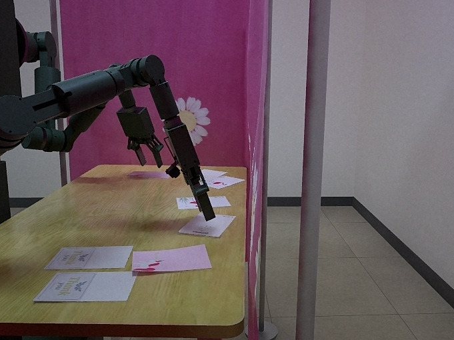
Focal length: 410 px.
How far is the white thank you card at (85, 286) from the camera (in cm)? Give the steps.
Physical size ≈ 14.1 cm
Endpoints: (45, 286), (132, 286)
Size in the image = 132 - 45 = 87 px
Depth = focal length × physical size / size in the image = 410 × 14.1 / 87 = 66.4 cm
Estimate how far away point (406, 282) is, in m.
2.212
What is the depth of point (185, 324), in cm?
57.8
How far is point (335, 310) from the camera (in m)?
1.935
